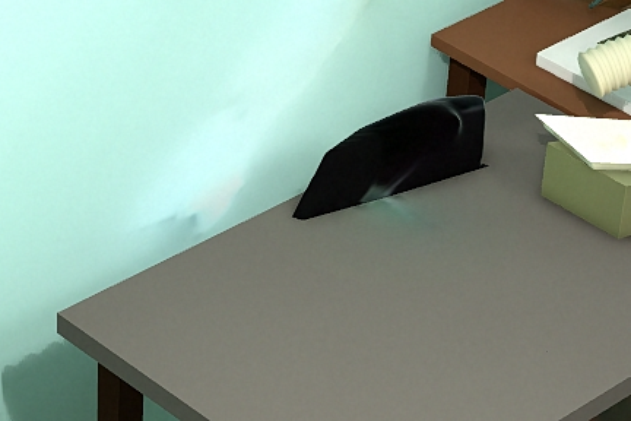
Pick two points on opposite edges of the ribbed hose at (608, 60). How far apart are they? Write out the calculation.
Physical size ≈ 6.1 cm
Endpoints: (601, 43), (619, 87)
Apparent size = √((619 - 601)² + (87 - 43)²) = 48 px
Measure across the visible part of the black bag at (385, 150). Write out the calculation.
Physical size ≈ 9.9 cm
Endpoints: (377, 121), (398, 192)
Apparent size = √((398 - 377)² + (192 - 121)²) = 74 px
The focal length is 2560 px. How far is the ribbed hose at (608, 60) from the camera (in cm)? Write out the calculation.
Depth = focal length · physical size / apparent size = 2560 · 6.1 / 48 = 325.3 cm
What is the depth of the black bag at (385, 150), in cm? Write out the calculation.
Depth = focal length · physical size / apparent size = 2560 · 9.9 / 74 = 342.5 cm
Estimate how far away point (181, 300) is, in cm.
310.5
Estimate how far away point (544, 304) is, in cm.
313.2
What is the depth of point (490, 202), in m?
3.317
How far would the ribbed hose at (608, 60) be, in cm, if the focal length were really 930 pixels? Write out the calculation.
Depth = focal length · physical size / apparent size = 930 · 6.1 / 48 = 118.2 cm
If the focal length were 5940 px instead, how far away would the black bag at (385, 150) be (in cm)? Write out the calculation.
Depth = focal length · physical size / apparent size = 5940 · 9.9 / 74 = 794.7 cm
